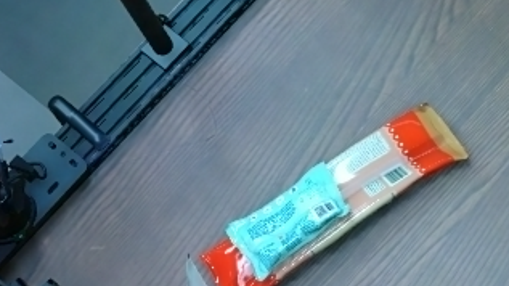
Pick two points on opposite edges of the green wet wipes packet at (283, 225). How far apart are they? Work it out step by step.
True span: about 12.5 cm
Edge pixels: (243, 253), (338, 188)
Span in pixels = sqrt((338 - 243)^2 + (253 - 188)^2) = 115 px
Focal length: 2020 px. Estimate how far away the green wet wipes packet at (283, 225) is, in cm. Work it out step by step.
Distance from the camera = focal length * true span / span in pixels = 2020 * 12.5 / 115 = 219.6 cm
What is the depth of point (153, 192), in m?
2.28
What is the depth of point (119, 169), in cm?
229.7
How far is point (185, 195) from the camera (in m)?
2.27
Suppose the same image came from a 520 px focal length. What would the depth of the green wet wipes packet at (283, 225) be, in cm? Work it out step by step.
Distance from the camera = focal length * true span / span in pixels = 520 * 12.5 / 115 = 56.5 cm
